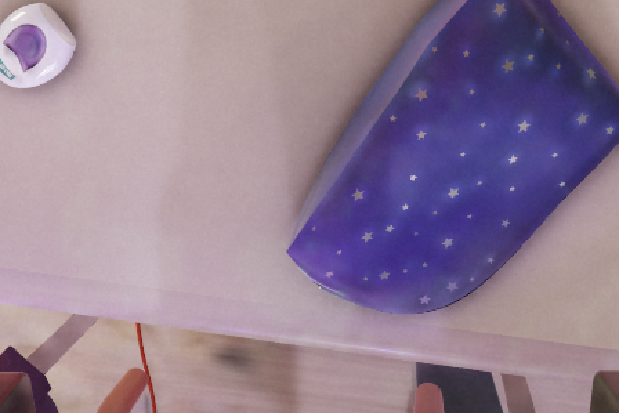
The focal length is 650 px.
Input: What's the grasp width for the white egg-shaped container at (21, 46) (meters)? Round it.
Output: approx. 0.05 m
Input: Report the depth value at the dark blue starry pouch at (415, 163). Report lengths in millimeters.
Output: approx. 326 mm
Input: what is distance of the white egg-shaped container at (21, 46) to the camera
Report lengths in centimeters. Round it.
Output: approx. 37 cm
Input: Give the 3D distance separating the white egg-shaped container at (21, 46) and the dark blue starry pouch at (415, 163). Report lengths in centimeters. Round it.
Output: approx. 23 cm
